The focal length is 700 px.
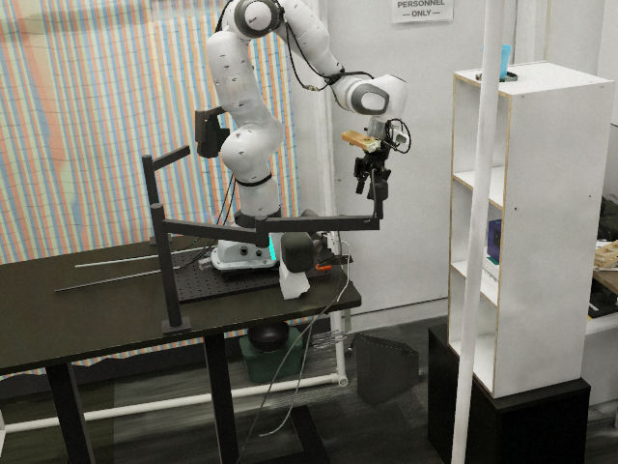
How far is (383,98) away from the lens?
76.80 inches

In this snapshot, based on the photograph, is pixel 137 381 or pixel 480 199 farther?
pixel 137 381

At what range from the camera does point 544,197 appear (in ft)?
6.071

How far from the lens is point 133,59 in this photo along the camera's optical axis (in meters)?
2.553

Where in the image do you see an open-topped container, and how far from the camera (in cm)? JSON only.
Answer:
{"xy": [390, 368], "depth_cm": 283.1}

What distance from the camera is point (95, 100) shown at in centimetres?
257.5

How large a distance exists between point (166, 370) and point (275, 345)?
1.900 ft

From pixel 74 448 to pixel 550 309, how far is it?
4.794 ft

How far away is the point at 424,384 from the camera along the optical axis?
116.30 inches

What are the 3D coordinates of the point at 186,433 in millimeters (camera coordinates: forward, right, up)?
(2765, -482, -794)

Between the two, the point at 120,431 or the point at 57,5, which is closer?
the point at 57,5

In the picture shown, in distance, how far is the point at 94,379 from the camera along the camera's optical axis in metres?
3.119

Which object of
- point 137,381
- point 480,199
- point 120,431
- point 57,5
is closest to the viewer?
point 480,199

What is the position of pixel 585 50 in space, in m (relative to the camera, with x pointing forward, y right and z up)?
(3.078, 1.215, 0.795)

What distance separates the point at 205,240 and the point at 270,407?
946mm

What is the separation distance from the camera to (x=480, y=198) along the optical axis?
1420 mm

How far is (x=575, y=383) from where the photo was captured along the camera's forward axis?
6.976ft

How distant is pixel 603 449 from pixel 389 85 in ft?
5.157
